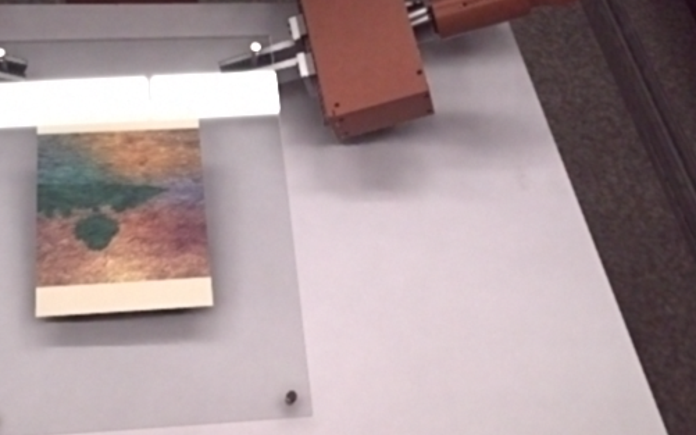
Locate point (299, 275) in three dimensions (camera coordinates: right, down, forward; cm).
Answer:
(-4.0, 4.7, 80.1)

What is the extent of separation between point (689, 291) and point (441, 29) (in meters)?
1.063

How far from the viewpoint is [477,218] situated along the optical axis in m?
0.865

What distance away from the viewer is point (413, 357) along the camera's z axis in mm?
777

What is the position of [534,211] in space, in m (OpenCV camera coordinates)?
(0.162, -0.006, 0.880)

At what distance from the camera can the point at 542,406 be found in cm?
77.2

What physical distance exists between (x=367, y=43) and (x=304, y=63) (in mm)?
56

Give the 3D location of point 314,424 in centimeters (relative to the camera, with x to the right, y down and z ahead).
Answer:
(-2.5, 15.1, 73.1)

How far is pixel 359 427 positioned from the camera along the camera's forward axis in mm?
736

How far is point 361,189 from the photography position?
2.830 ft

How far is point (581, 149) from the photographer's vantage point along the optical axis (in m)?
1.884

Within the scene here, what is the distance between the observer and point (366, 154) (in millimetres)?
886

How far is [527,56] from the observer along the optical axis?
2.008m

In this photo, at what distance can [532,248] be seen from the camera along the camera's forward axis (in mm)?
857
